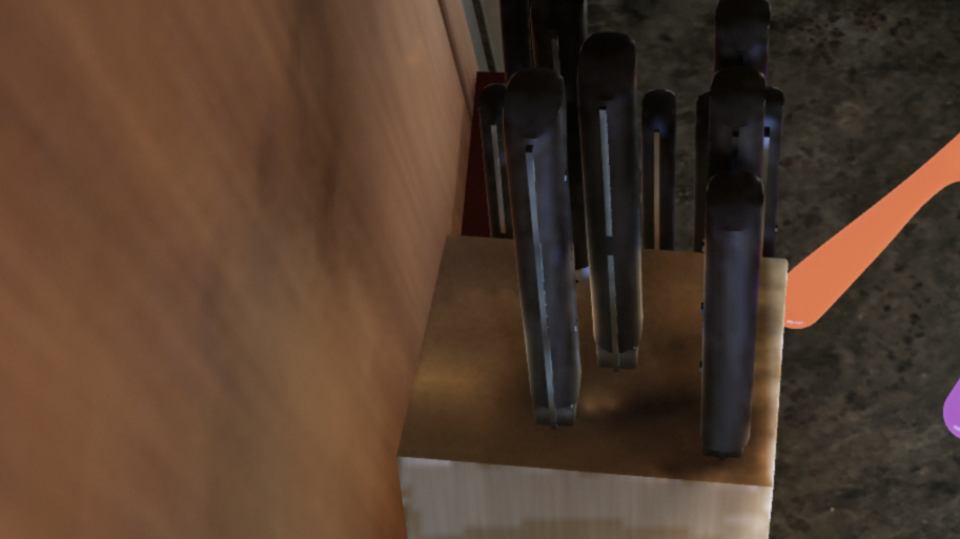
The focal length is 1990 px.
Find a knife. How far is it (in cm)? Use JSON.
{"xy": [724, 323], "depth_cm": 51.0}
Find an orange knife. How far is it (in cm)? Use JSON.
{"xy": [824, 286], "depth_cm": 80.2}
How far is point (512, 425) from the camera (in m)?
0.576
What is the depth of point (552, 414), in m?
0.568
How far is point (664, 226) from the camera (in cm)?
62.2
